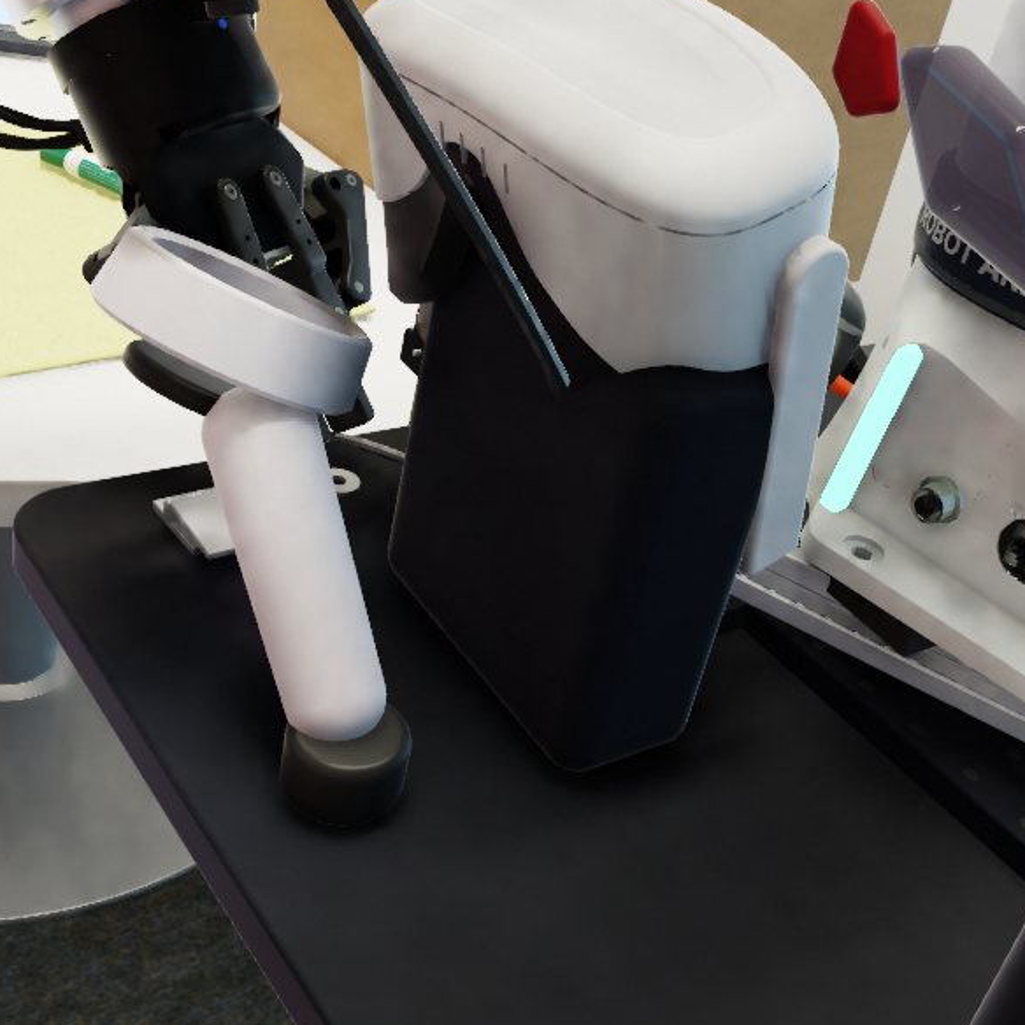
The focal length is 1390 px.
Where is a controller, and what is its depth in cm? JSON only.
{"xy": [339, 753], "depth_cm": 41.0}
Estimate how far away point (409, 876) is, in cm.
40.9
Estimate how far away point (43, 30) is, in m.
0.525
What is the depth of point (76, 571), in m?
0.492
